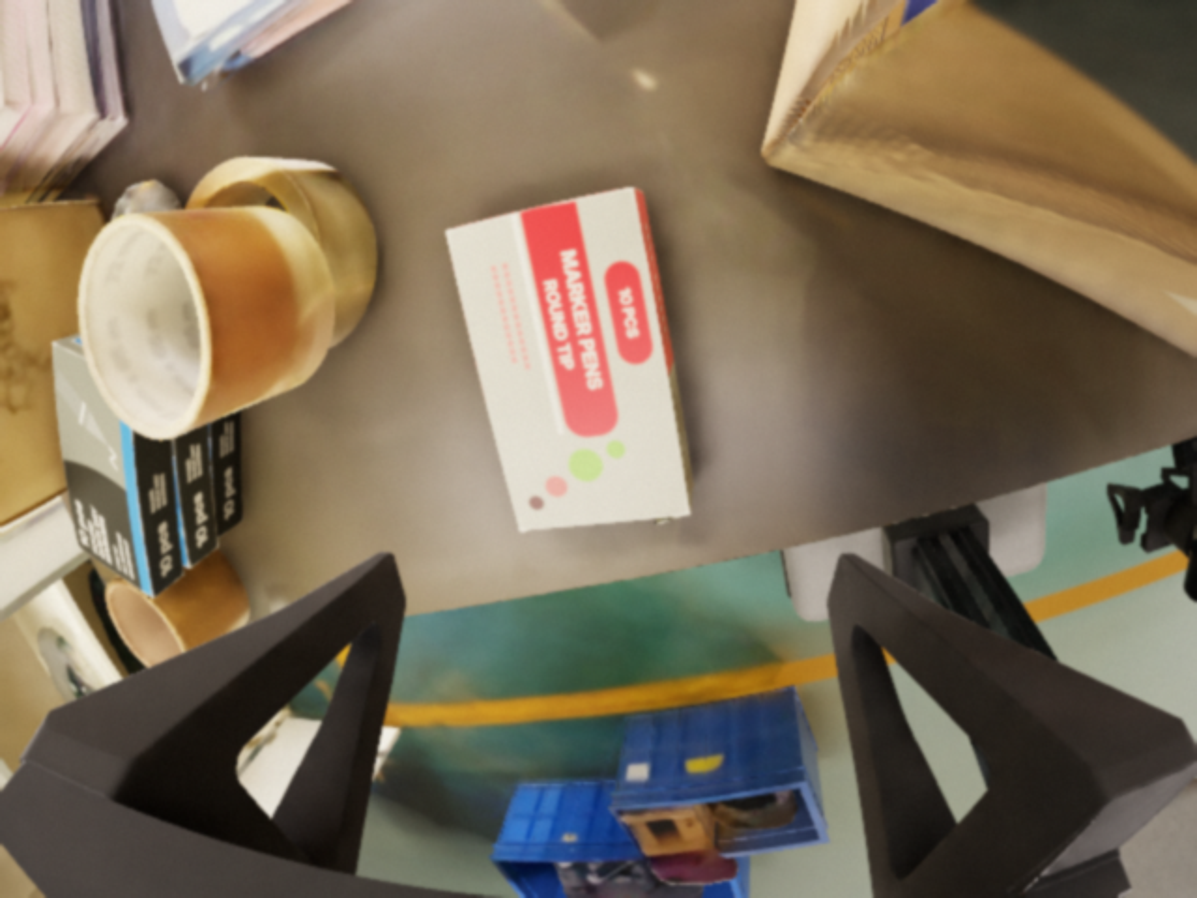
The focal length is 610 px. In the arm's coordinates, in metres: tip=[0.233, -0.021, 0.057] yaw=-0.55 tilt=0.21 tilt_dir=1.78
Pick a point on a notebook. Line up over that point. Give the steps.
Notebook: pixel (66, 60)
Where the gripper would land: (667, 393)
Offset right in the picture: about -0.343 m
Offset up in the picture: about 0.213 m
Picture right, in the arm's axes = (cos(yaw), sin(yaw)) = (cos(-0.55), sin(-0.55)) = (0.853, -0.523)
Picture up, in the arm's axes = (-sin(yaw), cos(yaw)) = (0.523, 0.853)
Move = offset right * picture right + offset up * picture up = -0.343 * (0.853, -0.523) + 0.213 * (0.523, 0.853) = (-0.181, 0.361) m
Goal = tip + move = (0.233, -0.021) + (-0.181, 0.361) = (0.052, 0.340) m
Distance to move = sqrt((-0.181)^2 + 0.361^2) = 0.404 m
Lined up already (within 0.02 m)? 0.404 >= 0.02, so no
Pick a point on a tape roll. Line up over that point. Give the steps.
Tape roll: pixel (154, 348)
Where the gripper would land: (667, 393)
Offset right in the picture: about -0.217 m
Offset up in the picture: about 0.034 m
Picture right, in the arm's axes = (cos(yaw), sin(yaw)) = (cos(-0.55), sin(-0.55)) = (0.853, -0.523)
Picture up, in the arm's axes = (-sin(yaw), cos(yaw)) = (0.523, 0.853)
Move = offset right * picture right + offset up * picture up = -0.217 * (0.853, -0.523) + 0.034 * (0.523, 0.853) = (-0.167, 0.142) m
Goal = tip + move = (0.233, -0.021) + (-0.167, 0.142) = (0.066, 0.121) m
Distance to move = sqrt((-0.167)^2 + 0.142^2) = 0.219 m
Lined up already (within 0.02 m)? 0.219 >= 0.02, so no
